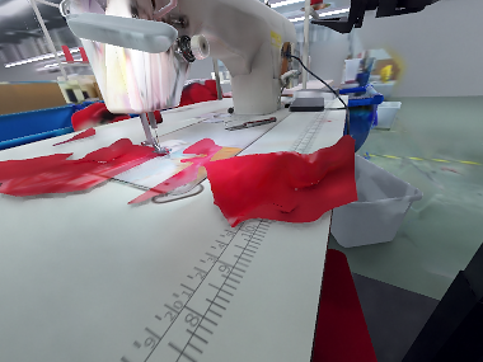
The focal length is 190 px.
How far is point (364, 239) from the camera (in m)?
1.016
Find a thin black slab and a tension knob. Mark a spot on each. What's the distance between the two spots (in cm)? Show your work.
Thin black slab: pixel (312, 106), depth ~ 44.6 cm
Tension knob: pixel (196, 47), depth ~ 19.4 cm
Offset in the image plane ~ 20.4 cm
Depth offset = 44.6 - 19.4 = 25.2 cm
Straight-line distance = sqrt(offset in the image plane**2 + depth offset**2) = sqrt(20.4**2 + 25.2**2) = 32.4 cm
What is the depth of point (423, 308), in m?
0.552
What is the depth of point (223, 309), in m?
0.082
